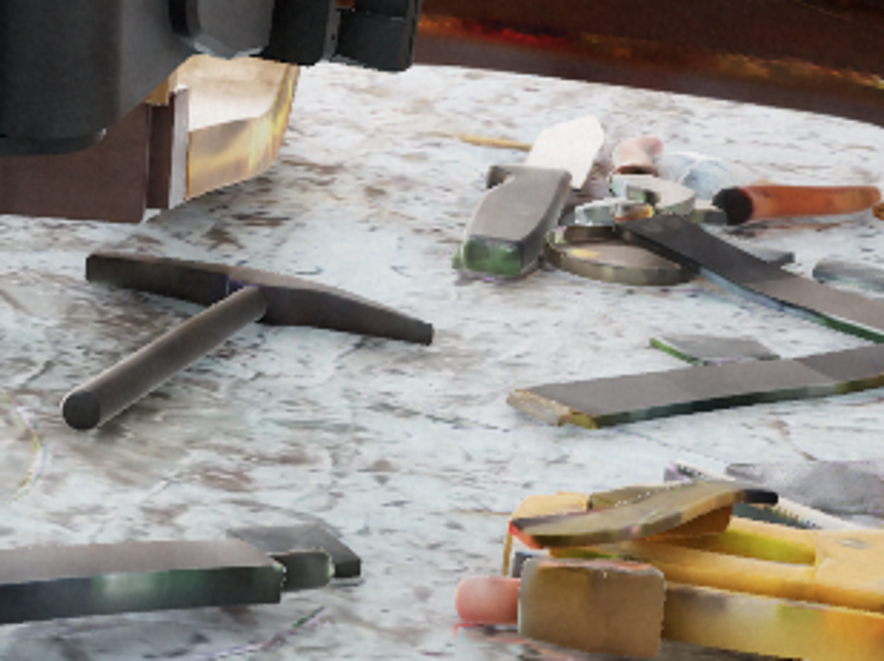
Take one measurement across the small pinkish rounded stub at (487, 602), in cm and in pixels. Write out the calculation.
Actual size ≈ 2.1 cm
Edge pixels: (455, 602), (517, 602)
Size in the image = 517 − 455 = 62 px
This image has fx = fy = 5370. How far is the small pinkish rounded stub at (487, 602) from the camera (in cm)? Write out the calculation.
Distance = focal length × actual size / size in the image = 5370 × 2.1 / 62 = 181.9 cm
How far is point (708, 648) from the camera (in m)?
1.805
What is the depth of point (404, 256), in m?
2.270
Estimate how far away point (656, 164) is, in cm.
244.2
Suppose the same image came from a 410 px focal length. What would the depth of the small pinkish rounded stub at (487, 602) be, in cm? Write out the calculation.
Distance = focal length × actual size / size in the image = 410 × 2.1 / 62 = 13.9 cm
